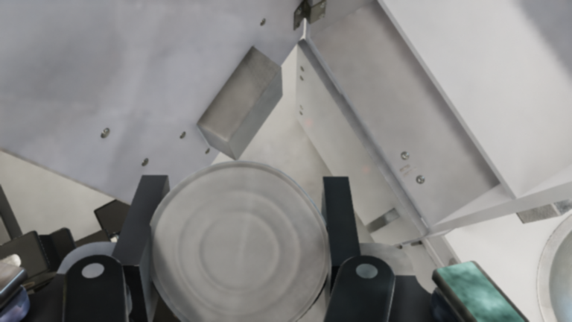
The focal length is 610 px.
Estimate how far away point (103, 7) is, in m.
0.268
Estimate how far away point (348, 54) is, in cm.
65.2
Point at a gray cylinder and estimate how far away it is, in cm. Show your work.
Pixel: (208, 269)
Opposite edges: (151, 241), (327, 241)
Apparent span = 327 - 151 = 176 px
True span ~ 4.2 cm
Distance = focal length * true span / apparent span = 610 * 4.2 / 176 = 14.6 cm
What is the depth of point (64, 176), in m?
0.337
